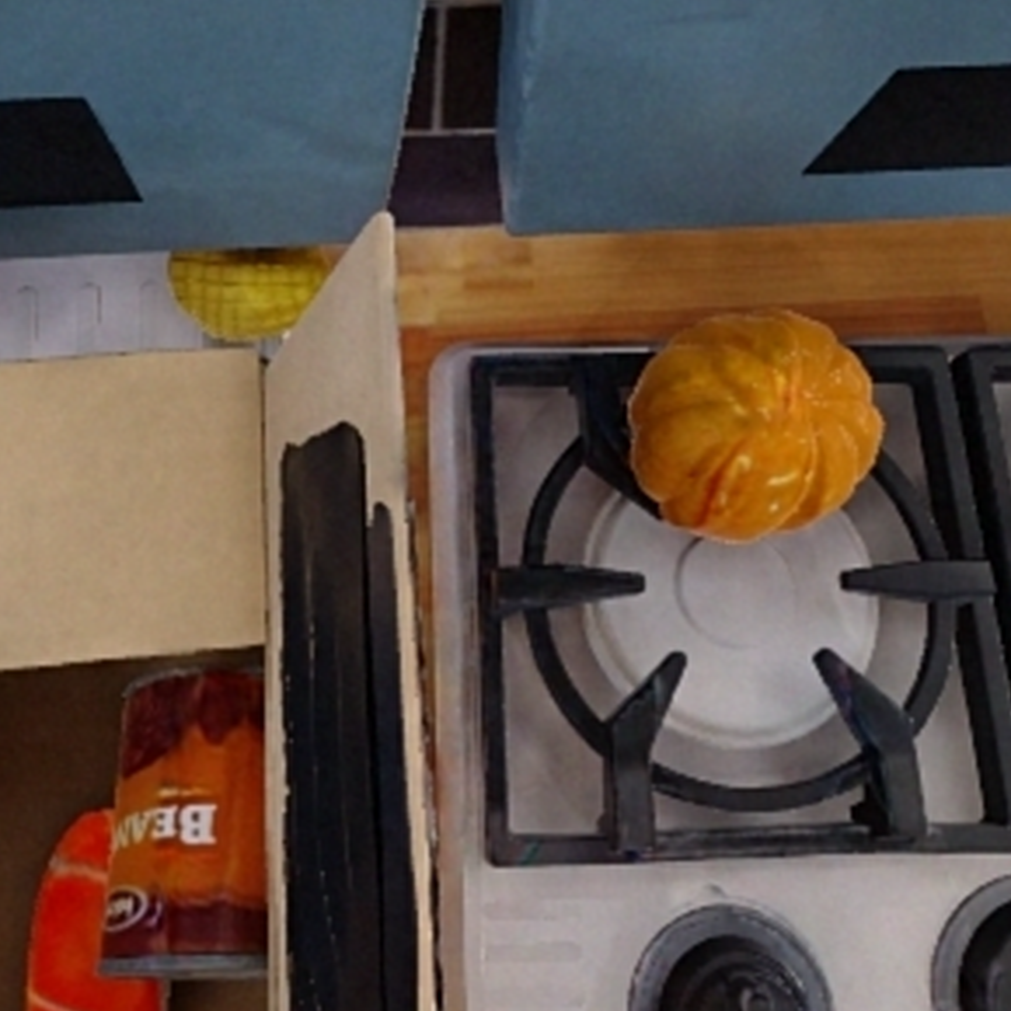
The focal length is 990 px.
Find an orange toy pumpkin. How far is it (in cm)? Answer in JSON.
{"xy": [782, 378], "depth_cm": 22.9}
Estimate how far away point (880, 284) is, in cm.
31.6
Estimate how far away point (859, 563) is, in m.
0.271
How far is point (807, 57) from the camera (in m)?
0.181
